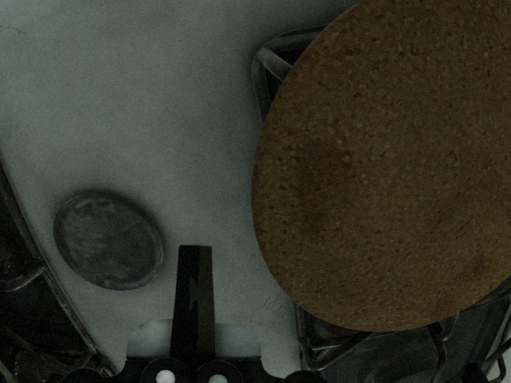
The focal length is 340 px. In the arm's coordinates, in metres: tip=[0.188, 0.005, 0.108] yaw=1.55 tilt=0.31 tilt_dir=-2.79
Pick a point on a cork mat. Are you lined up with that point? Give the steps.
Cork mat: at (451, 74)
Spot straight below the gripper: (218, 165)
Offset right in the picture ~ 0.095 m
Offset up in the picture ~ 0.063 m
Picture right, in the arm's axes = (cos(yaw), sin(yaw)) = (cos(1.55), sin(1.55)) = (0.021, 1.000)
Picture up, in the arm's axes = (-sin(yaw), cos(yaw)) = (-1.000, 0.021)
Move = offset right * picture right + offset up * picture up = 0.095 * (0.021, 1.000) + 0.063 * (-1.000, 0.021) = (-0.061, 0.096) m
New position = tip + move = (0.188, 0.005) + (-0.061, 0.096) = (0.127, 0.101) m
Length of the move = sqrt((-0.061)**2 + 0.096**2) = 0.114 m
Lined up (within 0.02 m)? 0.114 >= 0.02, so no
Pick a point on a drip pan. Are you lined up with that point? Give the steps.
Drip pan: at (11, 308)
Spot straight below the gripper: (218, 165)
Offset right in the picture ~ -0.212 m
Offset up in the picture ~ -0.182 m
Picture right, in the arm's axes = (cos(yaw), sin(yaw)) = (cos(1.55), sin(1.55)) = (0.021, 1.000)
Picture up, in the arm's axes = (-sin(yaw), cos(yaw)) = (-1.000, 0.021)
Move = offset right * picture right + offset up * picture up = -0.212 * (0.021, 1.000) + (-0.182) * (-1.000, 0.021) = (0.178, -0.216) m
New position = tip + move = (0.188, 0.005) + (0.178, -0.216) = (0.366, -0.211) m
Length of the move = sqrt(0.178**2 + (-0.216)**2) = 0.280 m
Lined up (within 0.02 m)? 0.280 >= 0.02, so no
